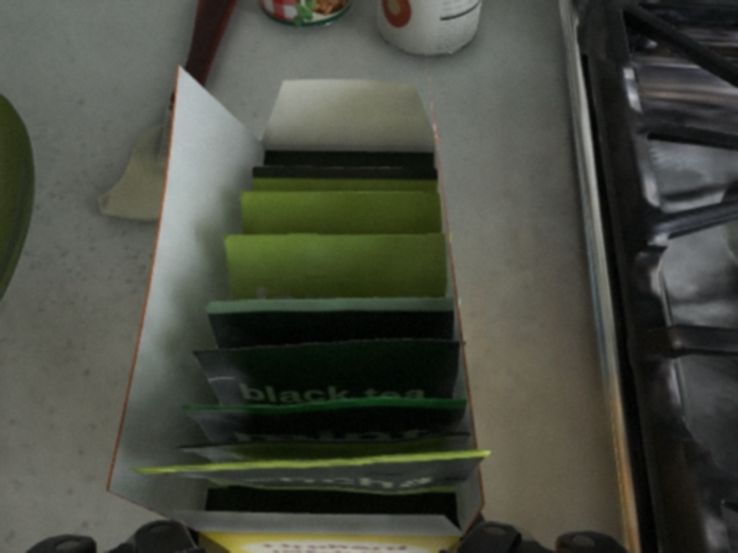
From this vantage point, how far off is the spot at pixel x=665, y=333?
Roughly 260 mm

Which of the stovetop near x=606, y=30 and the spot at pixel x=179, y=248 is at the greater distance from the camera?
The stovetop near x=606, y=30

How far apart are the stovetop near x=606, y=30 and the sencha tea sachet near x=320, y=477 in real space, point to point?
Roughly 358 mm

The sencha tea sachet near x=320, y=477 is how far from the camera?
Roughly 113 mm

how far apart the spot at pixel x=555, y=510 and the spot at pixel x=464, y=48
Roughly 317 mm

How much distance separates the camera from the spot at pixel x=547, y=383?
Roughly 290 mm

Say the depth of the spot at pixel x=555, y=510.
Roughly 259 mm

